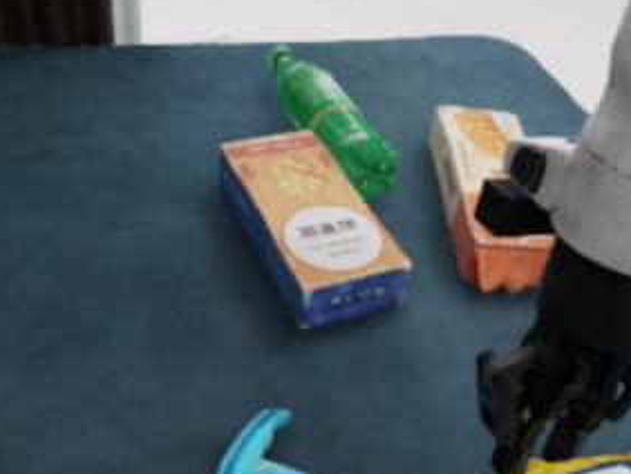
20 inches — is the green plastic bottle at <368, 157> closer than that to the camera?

no

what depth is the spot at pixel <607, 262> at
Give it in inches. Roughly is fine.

14 inches

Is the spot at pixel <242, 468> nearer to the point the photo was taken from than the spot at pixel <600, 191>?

no

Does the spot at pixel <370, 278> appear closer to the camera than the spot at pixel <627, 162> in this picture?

no

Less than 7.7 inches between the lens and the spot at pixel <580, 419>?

no

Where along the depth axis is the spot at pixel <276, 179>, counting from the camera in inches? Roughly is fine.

28 inches

